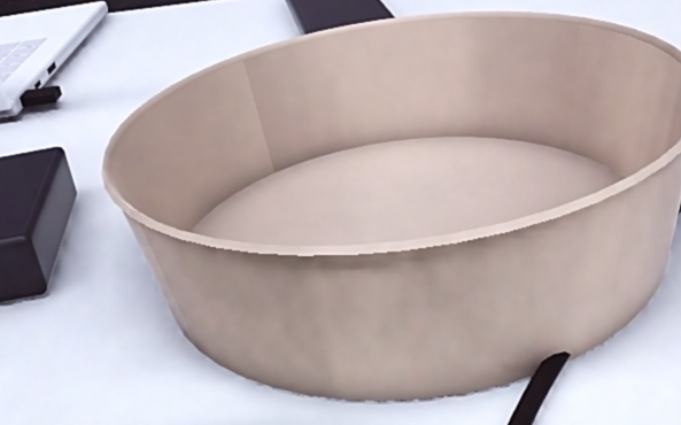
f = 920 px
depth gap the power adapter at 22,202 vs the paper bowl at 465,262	11.5 centimetres
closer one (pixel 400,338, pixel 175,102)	Pixel 400,338
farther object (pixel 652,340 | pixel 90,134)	Pixel 90,134
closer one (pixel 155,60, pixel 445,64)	Pixel 445,64
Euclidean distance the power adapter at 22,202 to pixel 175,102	6.7 centimetres
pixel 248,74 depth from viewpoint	36.2 centimetres
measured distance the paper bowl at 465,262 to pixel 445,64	17.1 centimetres
